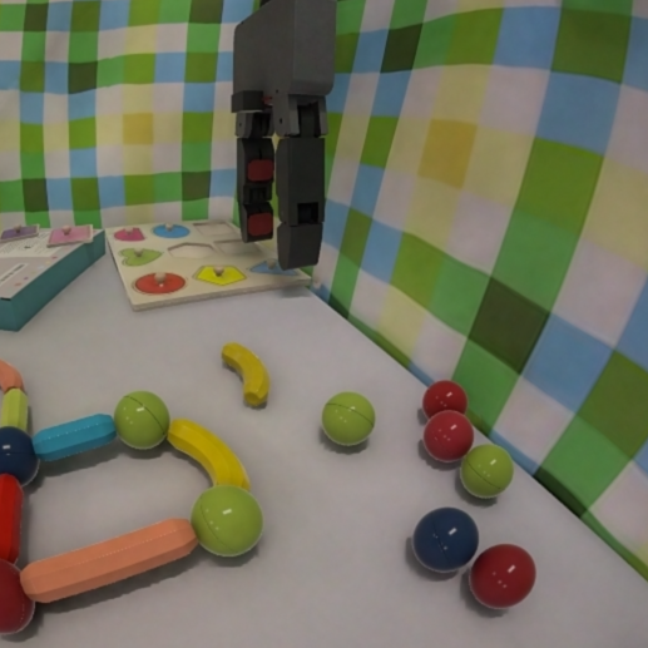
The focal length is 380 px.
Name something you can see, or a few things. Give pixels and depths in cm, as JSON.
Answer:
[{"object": "red ball", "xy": [504, 583], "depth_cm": 13.4}, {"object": "long orange strut", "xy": [164, 542], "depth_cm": 13.3}, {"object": "yellow arch", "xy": [197, 448], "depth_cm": 19.9}, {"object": "wooden shape puzzle board", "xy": [221, 246], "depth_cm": 54.2}]

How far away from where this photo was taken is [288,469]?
0.219 m

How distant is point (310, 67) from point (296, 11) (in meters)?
0.057

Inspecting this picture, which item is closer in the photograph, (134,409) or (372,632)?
(372,632)

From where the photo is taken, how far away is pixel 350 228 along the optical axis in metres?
0.413

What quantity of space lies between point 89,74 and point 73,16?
0.372 feet

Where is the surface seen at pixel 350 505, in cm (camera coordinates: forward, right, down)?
(20.2, 1.5, 10.4)

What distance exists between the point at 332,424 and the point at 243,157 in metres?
0.357

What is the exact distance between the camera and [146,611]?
123mm

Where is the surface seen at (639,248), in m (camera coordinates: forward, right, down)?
(0.165, 0.183, -0.046)

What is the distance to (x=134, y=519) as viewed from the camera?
0.165 metres

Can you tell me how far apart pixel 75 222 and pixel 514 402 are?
711 millimetres

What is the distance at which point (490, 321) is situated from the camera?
0.859 feet

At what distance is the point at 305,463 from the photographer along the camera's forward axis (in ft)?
0.740

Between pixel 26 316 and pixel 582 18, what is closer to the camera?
pixel 582 18

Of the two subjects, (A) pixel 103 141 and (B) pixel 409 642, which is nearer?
(B) pixel 409 642

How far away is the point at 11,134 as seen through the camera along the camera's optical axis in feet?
1.474

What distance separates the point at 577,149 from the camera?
7.33 inches
